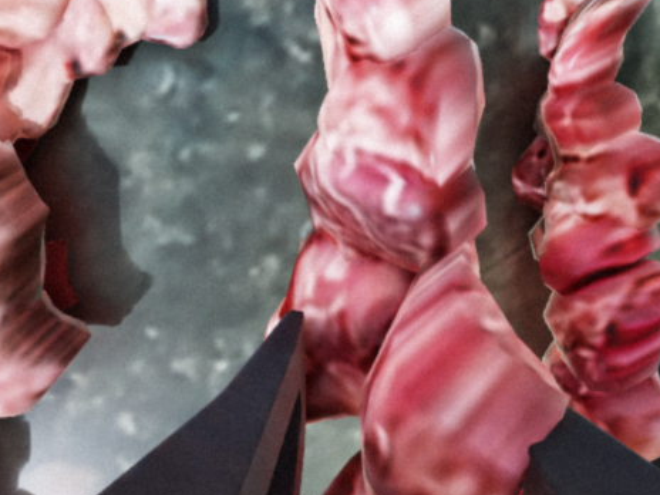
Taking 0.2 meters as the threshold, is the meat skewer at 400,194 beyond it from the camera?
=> no
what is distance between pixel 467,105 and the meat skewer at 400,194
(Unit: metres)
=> about 0.016 meters
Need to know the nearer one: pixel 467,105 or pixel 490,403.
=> pixel 490,403
